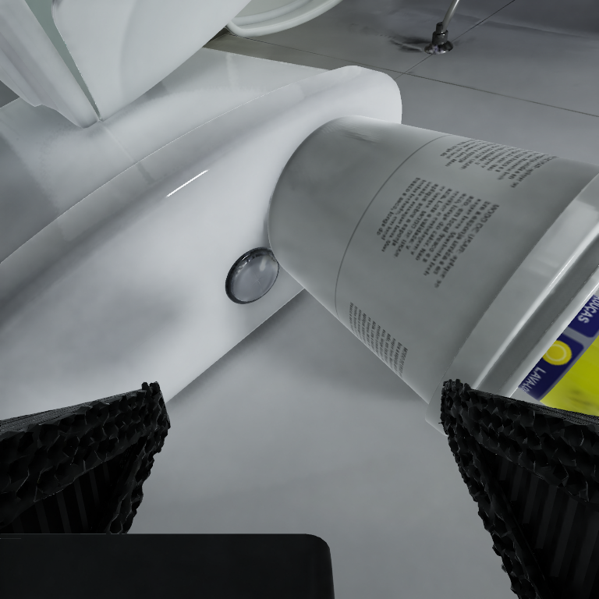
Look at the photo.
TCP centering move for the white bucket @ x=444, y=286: Right: 2.4 inches, up: 1.2 inches
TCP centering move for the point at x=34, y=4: Left: 8.1 inches, up: 8.4 inches
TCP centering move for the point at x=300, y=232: Left: 0.0 inches, up: 1.9 inches
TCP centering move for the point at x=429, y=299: Right: 2.2 inches, up: 0.9 inches
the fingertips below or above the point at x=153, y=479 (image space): Above
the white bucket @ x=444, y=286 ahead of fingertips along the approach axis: 1.7 inches
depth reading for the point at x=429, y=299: 6.1 inches
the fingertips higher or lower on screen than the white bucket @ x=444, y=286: Lower
